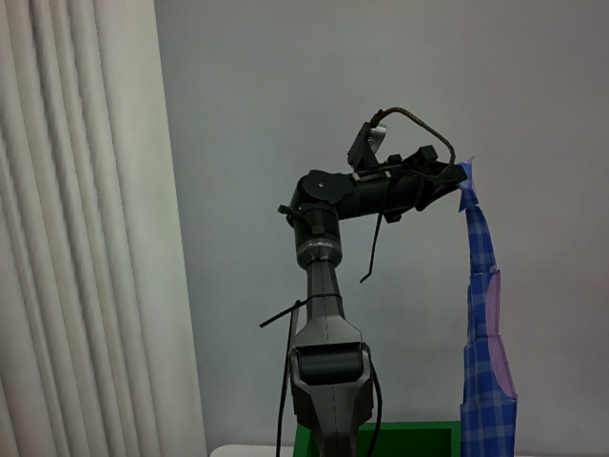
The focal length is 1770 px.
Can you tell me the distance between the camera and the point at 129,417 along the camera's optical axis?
9.551ft

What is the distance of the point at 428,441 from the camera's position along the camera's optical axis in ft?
9.447

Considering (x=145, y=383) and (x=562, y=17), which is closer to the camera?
(x=562, y=17)

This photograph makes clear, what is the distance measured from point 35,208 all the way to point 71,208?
0.182ft

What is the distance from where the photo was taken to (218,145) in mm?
2780

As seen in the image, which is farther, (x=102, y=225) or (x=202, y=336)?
(x=202, y=336)

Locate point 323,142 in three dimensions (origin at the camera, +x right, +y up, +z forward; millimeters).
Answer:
(29, 134, 2745)

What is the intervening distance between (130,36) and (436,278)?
0.622 meters

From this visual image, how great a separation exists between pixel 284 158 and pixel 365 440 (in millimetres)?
488

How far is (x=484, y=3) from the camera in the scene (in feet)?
8.518

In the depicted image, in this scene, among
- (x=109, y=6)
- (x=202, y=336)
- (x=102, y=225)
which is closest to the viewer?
(x=109, y=6)

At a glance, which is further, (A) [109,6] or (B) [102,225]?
(B) [102,225]

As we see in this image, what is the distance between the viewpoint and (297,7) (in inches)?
104.38

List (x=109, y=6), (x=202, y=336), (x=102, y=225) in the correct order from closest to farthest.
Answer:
(x=109, y=6), (x=102, y=225), (x=202, y=336)

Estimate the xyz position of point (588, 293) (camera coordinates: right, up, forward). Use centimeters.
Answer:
(44.7, -10.3, 278.3)

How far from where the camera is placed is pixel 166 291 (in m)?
2.849

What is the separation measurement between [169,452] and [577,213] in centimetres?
80.1

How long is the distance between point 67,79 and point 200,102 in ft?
0.814

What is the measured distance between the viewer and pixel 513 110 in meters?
2.665

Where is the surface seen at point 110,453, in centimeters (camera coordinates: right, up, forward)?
(-32.5, -37.8, 296.8)

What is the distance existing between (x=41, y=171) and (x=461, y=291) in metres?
0.694

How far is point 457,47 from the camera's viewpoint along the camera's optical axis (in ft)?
8.645

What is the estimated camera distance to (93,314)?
110.07 inches
